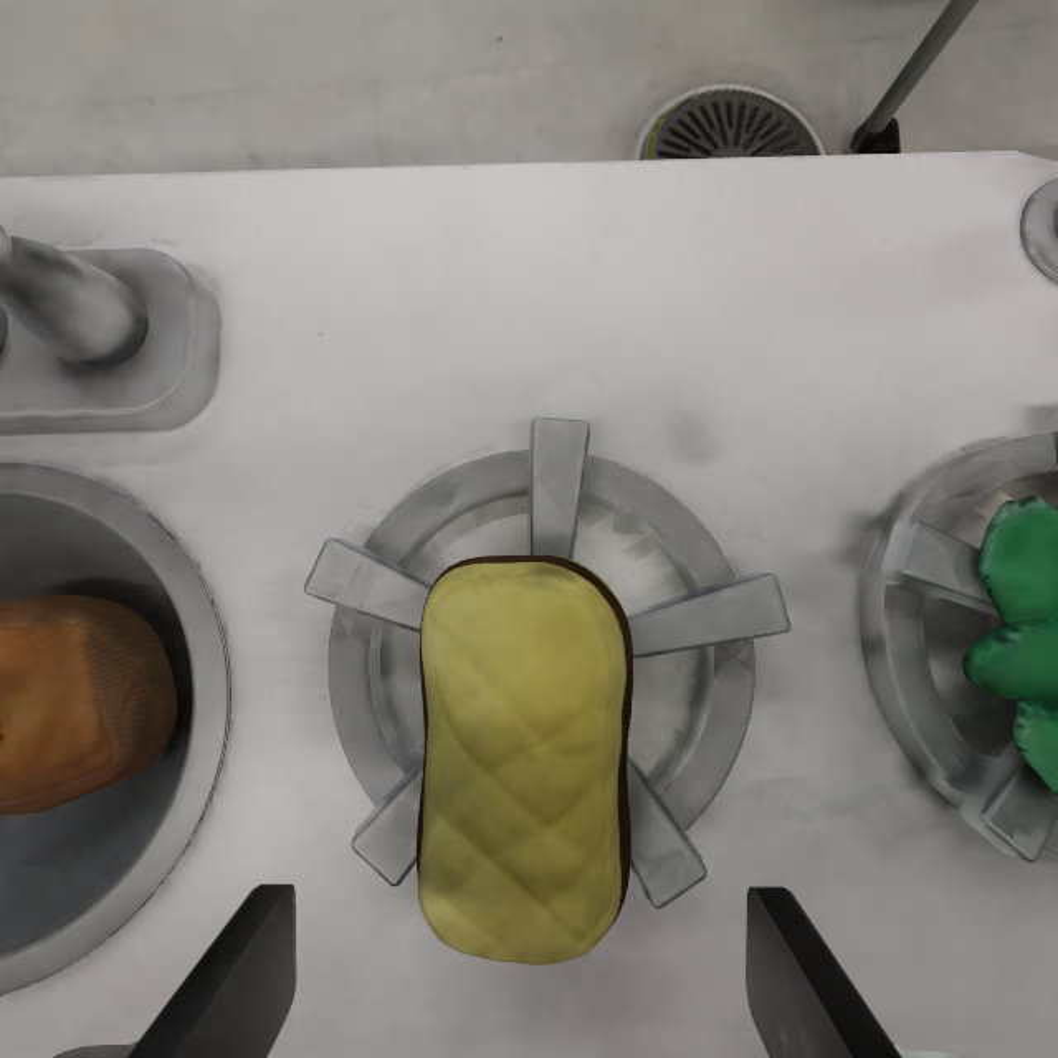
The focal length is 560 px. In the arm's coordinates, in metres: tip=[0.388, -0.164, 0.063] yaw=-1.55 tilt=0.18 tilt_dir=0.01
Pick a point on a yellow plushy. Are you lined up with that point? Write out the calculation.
Yellow plushy: at (490, 819)
Spot straight below the gripper: (526, 882)
Offset right in the picture ≈ -0.008 m
Offset up in the picture ≈ 0.013 m
Picture right, in the arm's axes = (cos(yaw), sin(yaw)) = (cos(-1.55), sin(-1.55)) = (0.021, -1.000)
Picture up, in the arm's axes = (-sin(yaw), cos(yaw)) = (1.000, 0.021)
Move = offset right × picture right + offset up × picture up = -0.008 × (0.021, -1.000) + 0.013 × (1.000, 0.021) = (0.013, 0.008) m
Target = tip + move = (0.388, -0.164) + (0.013, 0.008) = (0.401, -0.156) m
Length of the move = √(0.013² + 0.008²) = 0.015 m
Lined up (within 0.02 m)? 0.015 < 0.02, so yes
